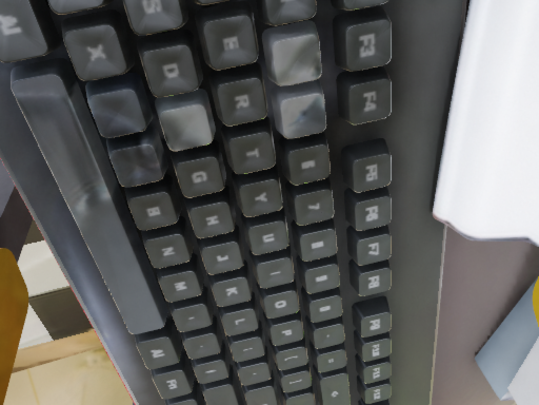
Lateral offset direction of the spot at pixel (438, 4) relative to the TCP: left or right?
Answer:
The spot at pixel (438, 4)? right.
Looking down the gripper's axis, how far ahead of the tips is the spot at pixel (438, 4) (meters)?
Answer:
Approx. 0.101 m.
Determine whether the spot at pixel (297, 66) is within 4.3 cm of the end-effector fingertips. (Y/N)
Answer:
N
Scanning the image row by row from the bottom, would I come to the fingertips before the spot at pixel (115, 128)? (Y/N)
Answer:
Y.
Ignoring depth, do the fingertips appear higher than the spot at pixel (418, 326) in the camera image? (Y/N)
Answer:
Y.
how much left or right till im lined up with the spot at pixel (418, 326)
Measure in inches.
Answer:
Something like 3.0 in to the right.
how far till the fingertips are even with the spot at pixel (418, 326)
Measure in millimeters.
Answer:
Around 99 mm forward.
